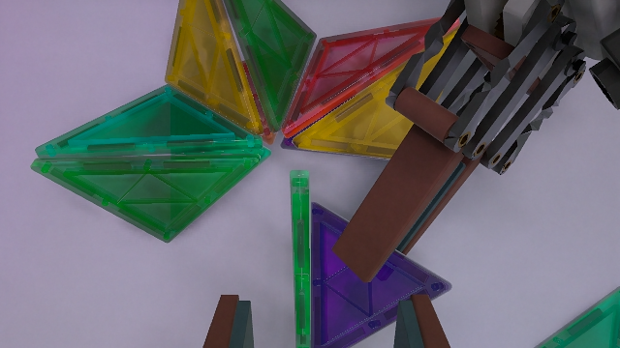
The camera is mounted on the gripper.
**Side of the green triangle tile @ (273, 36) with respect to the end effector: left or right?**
Hmm, left.

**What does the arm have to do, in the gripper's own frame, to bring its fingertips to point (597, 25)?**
Shift 9.4 cm to the right, 5.9 cm up and 7.9 cm forward.

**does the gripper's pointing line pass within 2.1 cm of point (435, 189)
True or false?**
false

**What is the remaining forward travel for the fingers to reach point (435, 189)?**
Close to 6.9 cm.

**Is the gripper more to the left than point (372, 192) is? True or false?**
true

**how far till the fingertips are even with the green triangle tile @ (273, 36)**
15.0 cm ahead.

